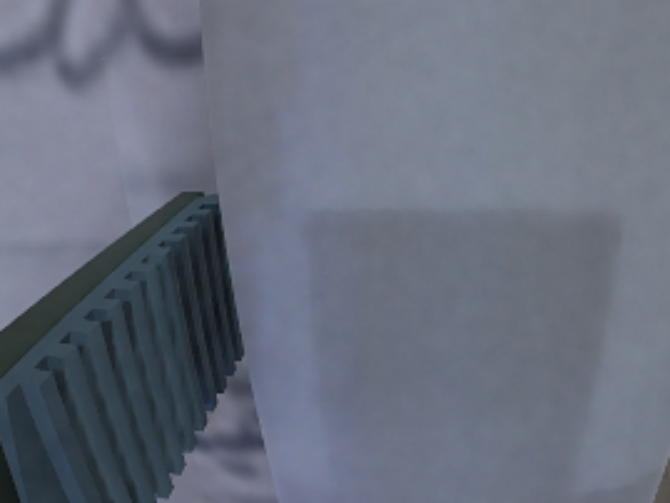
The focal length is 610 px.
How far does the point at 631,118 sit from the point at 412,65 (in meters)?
0.018

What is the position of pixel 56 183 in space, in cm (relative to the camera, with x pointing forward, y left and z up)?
(8.9, 4.4, 1.0)

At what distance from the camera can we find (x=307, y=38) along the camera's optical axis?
0.146ft

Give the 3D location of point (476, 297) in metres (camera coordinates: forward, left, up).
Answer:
(0.050, -0.012, -0.004)

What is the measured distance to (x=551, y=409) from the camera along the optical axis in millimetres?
56

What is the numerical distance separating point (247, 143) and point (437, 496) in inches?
1.65

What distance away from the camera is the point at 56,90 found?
0.271ft

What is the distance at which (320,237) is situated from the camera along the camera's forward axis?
5.2cm

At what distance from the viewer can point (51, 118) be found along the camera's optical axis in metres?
0.084

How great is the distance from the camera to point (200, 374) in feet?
0.246

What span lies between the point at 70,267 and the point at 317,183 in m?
0.063

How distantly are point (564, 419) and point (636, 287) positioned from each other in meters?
0.016

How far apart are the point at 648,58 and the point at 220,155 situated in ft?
0.129

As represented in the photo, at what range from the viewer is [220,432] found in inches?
4.28

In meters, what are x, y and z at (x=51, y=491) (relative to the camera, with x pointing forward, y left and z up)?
(0.046, 0.024, -0.020)

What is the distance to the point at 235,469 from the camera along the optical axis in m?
0.113

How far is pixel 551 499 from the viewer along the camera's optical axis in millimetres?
63

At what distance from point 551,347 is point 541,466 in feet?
0.054
